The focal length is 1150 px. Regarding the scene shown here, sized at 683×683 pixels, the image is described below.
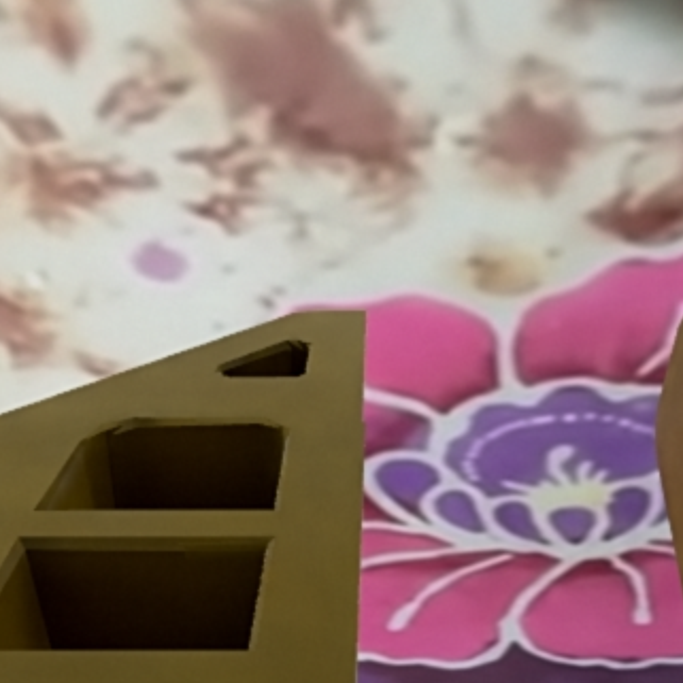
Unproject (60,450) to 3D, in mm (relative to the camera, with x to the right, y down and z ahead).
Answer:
(-15, 6, 60)

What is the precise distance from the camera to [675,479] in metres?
0.09

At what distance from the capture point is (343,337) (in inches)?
2.97

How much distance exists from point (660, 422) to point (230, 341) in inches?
1.43

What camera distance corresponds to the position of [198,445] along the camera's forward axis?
2.53 inches

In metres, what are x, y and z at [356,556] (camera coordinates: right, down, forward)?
(0.001, 0.009, 0.050)

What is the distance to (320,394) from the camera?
0.218 ft

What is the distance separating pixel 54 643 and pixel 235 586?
10mm

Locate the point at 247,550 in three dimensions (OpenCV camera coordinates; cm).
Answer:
(-0.4, 0.9, 5.1)

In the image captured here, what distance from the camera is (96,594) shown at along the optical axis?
2.10 inches

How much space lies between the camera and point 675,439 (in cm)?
8.7

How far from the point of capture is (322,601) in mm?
47

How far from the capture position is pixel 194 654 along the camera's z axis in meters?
0.04

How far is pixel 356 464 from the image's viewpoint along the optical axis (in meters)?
0.06
